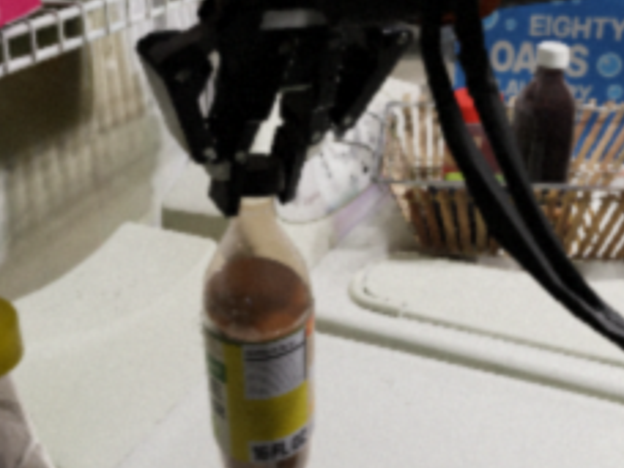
Prompt: Which is farther from the spot the photo was taken from, the point at (343, 400) or the brown bottle at (272, 313)? Reply in plain English.
Response: The point at (343, 400) is farther.

Prompt: Give the depth of the point at (584, 343) relative to the camera. Reply in plain English.
Response: Roughly 0.671 m.

Prompt: which of the point at (88, 466) and the point at (190, 291) does the camera see from farther away
Reply in plain English.
Response: The point at (190, 291) is farther.

